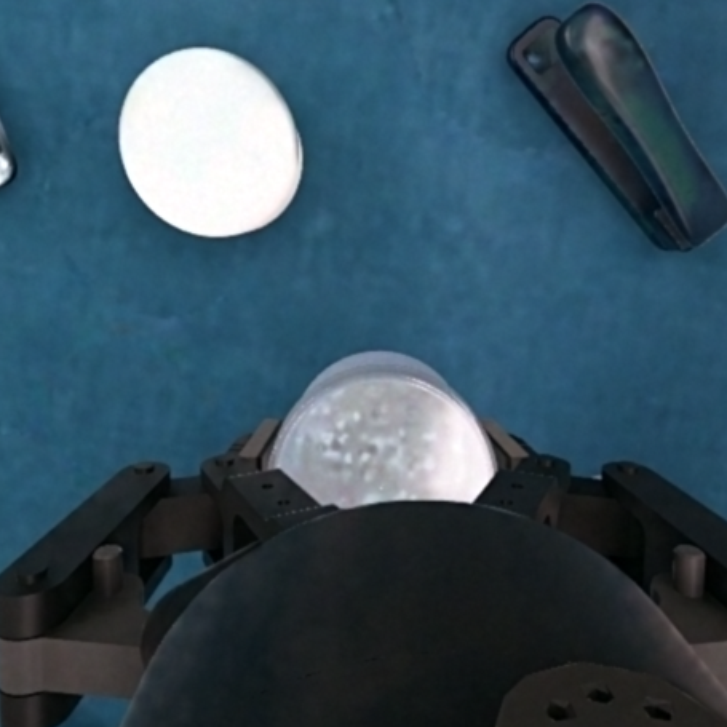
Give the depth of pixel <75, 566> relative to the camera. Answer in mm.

Roughly 115 millimeters.

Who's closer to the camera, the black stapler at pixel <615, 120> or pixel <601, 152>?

The black stapler at pixel <615, 120>.

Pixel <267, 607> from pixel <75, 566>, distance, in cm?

Roughly 7 centimeters.

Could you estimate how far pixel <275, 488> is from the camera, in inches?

Roughly 5 inches.

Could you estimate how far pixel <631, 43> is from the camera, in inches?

Roughly 9 inches.

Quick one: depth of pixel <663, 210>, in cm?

Roughly 28 centimeters.

